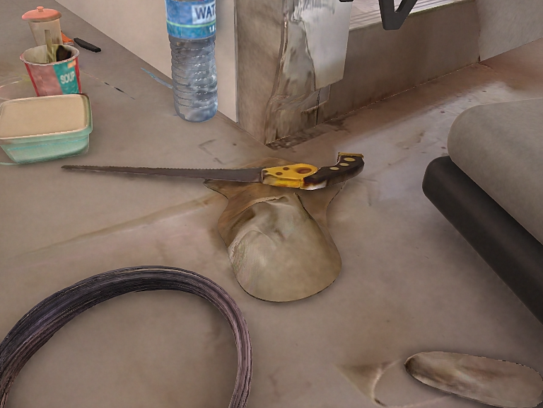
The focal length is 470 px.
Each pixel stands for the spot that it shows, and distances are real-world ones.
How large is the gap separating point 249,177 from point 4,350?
1.386 ft

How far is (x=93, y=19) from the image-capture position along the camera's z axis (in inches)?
54.30

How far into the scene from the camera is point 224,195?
2.495 ft

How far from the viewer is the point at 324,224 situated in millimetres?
703

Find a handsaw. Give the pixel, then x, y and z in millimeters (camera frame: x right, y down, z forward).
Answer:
(342, 171), at (113, -51, 755)

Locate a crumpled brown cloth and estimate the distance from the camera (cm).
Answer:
(264, 235), 61.2 cm

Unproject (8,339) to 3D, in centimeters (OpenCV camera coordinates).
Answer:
(-26.5, 13.6, 47.7)

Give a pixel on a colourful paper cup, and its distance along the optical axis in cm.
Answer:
(59,75), 92.2 cm

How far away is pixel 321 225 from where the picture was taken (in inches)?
27.18

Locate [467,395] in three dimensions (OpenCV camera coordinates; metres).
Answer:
(0.203, 0.198, 0.489)

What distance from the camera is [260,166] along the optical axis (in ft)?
2.642

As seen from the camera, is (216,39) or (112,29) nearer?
(216,39)

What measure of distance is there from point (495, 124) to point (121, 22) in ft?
3.289

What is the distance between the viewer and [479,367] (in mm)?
513

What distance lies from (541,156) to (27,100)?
84.9 centimetres

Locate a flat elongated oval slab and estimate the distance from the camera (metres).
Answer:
(491, 387), 0.494 metres

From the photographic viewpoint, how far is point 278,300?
23.05 inches

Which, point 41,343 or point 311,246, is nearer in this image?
point 41,343

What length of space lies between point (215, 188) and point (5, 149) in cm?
35.8

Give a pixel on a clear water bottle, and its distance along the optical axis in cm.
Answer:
[189, 42], 84.6 cm

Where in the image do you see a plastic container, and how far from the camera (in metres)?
(54, 148), 0.814 metres

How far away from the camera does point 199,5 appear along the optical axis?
2.653 ft

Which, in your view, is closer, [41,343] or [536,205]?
[536,205]
